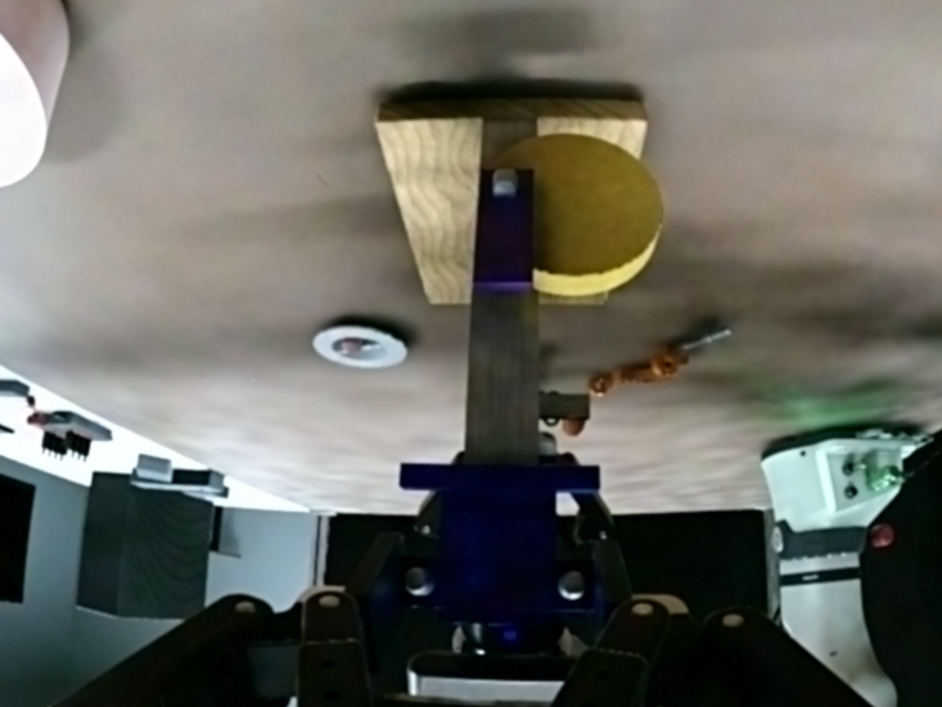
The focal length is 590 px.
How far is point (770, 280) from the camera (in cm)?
35.6
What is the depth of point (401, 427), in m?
0.69
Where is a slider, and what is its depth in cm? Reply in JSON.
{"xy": [504, 556], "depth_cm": 15.4}
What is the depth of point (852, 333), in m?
0.42
